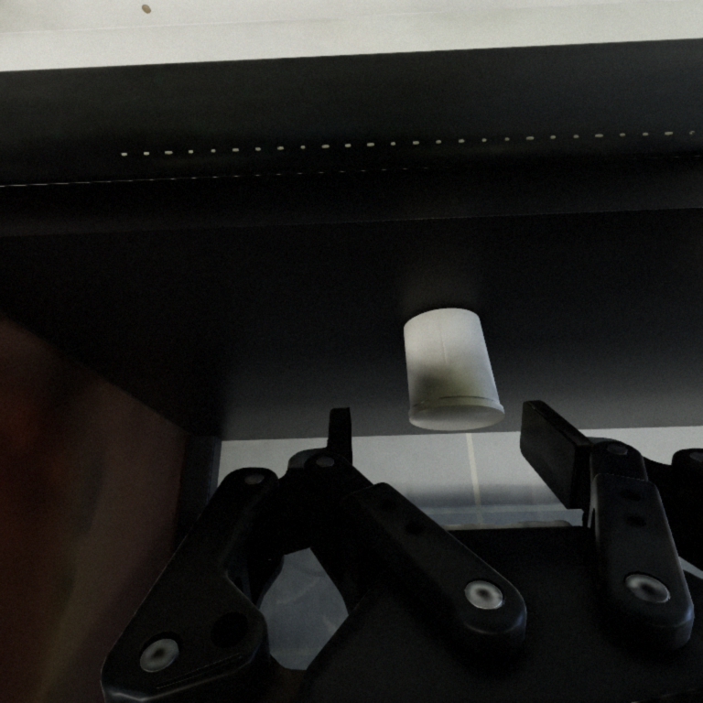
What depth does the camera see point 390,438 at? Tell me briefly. Point 390,438 sits about 42.1 centimeters away.
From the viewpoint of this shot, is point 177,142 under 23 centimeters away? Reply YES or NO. YES.
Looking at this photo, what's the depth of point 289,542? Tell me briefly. That's 11.1 centimeters.
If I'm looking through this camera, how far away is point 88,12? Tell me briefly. About 65.7 centimeters.
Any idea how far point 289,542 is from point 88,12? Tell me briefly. Roughly 87.5 centimeters in a straight line.
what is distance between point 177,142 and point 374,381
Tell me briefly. Somewhere around 18.8 centimeters.
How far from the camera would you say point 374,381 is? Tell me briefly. Looks like 28.1 centimeters.
